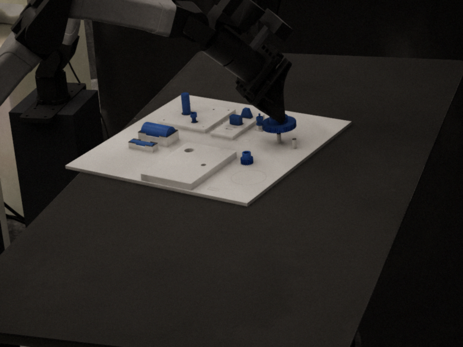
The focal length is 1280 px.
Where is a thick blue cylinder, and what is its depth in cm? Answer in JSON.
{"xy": [154, 128], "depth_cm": 236.0}
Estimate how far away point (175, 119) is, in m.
2.447
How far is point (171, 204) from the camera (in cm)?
214.3
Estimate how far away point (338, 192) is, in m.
2.144
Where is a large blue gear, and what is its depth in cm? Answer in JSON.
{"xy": [276, 128], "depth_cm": 228.8}
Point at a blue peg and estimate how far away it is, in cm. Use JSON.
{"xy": [185, 105], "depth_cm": 246.0}
